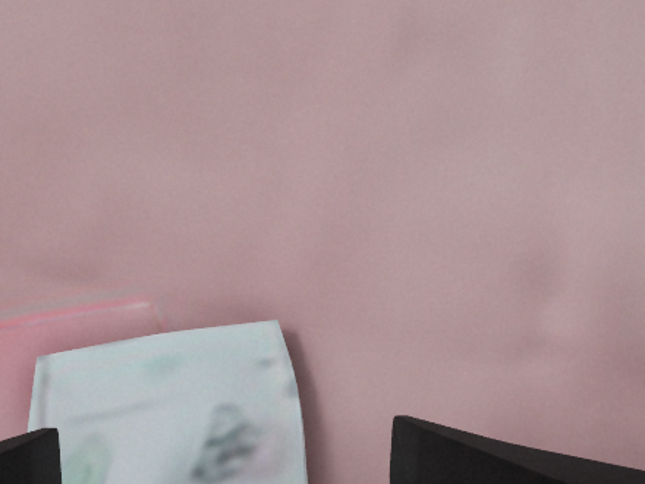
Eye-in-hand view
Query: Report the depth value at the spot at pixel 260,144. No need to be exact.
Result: Roughly 22 cm.
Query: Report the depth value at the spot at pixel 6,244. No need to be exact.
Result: Roughly 19 cm.
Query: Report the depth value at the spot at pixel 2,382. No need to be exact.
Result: Roughly 18 cm.
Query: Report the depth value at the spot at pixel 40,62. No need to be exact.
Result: Roughly 21 cm.
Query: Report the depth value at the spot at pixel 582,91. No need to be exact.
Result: Roughly 24 cm.
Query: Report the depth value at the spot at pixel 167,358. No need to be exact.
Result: Roughly 17 cm.
